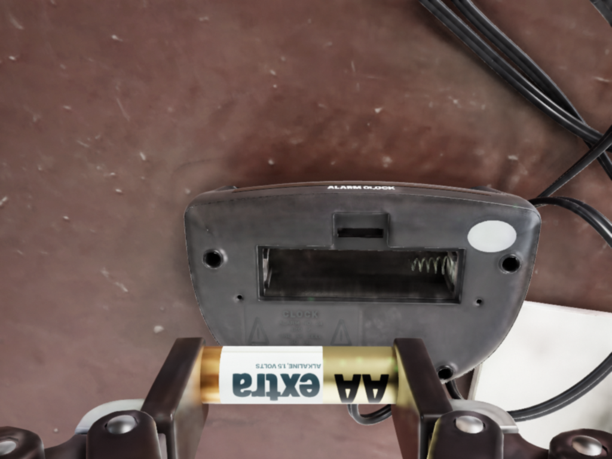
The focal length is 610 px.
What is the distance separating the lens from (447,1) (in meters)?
0.20

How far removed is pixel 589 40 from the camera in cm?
19.9

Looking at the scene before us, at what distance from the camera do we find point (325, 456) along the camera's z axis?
9.43 inches

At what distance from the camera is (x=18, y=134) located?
20.8cm

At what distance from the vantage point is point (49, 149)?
0.685 ft

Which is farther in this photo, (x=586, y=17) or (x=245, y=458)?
(x=245, y=458)

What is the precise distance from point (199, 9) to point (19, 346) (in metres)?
0.14

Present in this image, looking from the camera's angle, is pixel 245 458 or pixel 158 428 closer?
pixel 158 428

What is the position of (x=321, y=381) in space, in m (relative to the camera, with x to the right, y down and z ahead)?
(0.004, 0.036, 0.143)

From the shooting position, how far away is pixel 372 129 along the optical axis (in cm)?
20.7

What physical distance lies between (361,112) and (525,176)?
61mm

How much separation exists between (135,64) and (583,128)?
147mm

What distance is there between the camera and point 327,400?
0.14m

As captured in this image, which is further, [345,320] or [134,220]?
[134,220]

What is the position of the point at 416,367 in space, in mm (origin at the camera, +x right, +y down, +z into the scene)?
(24, 31, 134)

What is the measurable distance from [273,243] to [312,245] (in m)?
0.01

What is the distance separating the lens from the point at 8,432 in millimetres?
106
